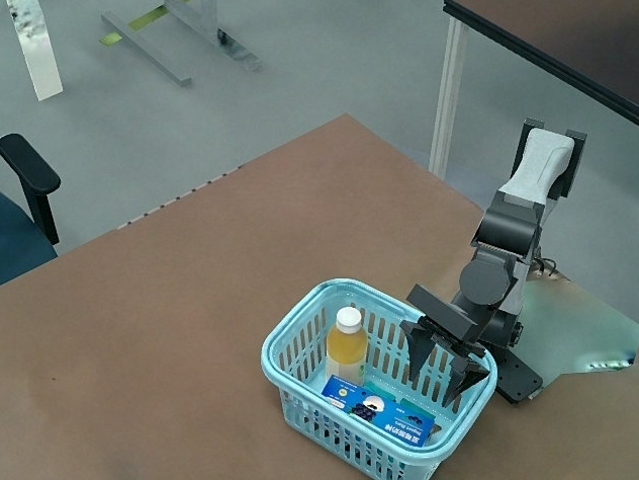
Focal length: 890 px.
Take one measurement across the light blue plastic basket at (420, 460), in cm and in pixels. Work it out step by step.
Real size ≈ 33.0 cm
Edges: (282, 320), (463, 435)
Size in the image = √((463 - 282)² + (435 - 320)²) = 214 px
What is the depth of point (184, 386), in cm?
153.6
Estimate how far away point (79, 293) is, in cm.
168.9
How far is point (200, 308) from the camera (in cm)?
165.6
